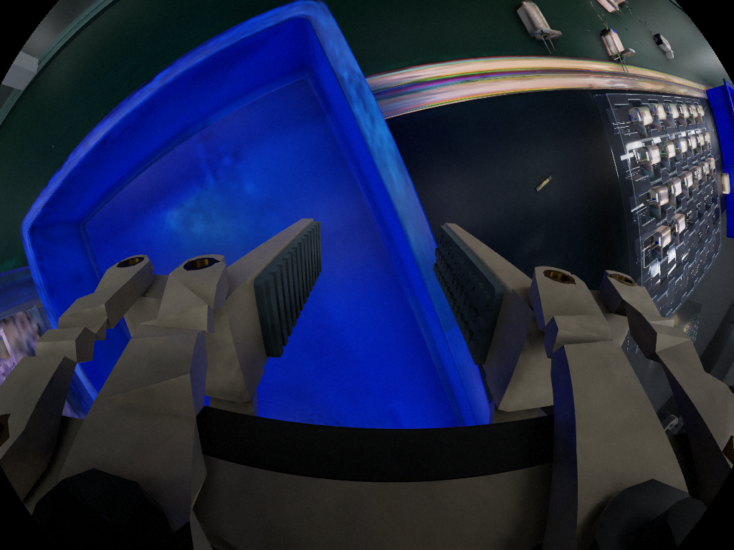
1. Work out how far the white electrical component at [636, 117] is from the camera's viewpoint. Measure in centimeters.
20.6 centimeters
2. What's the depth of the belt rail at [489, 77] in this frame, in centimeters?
20.2 centimeters
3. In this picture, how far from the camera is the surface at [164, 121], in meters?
0.145 meters
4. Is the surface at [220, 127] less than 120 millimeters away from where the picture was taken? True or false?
false
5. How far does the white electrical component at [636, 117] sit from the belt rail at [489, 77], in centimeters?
23.4 centimeters
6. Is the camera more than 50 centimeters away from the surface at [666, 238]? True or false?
false
